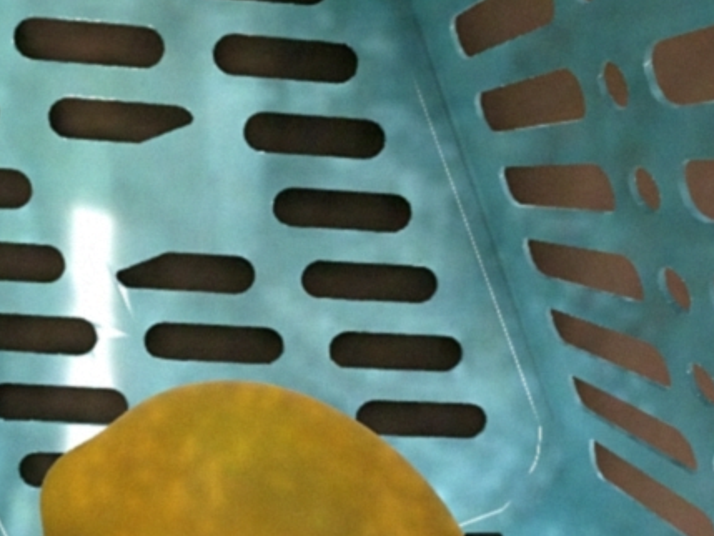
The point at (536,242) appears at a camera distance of 9.4 inches.
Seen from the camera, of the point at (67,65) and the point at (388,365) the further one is the point at (388,365).
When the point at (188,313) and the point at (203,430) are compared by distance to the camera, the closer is the point at (203,430).
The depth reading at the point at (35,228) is 8.4 inches.
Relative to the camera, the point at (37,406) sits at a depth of 8.9 inches.
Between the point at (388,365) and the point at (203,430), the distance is 4.6 inches.
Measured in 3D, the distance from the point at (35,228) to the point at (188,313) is 1.9 inches.
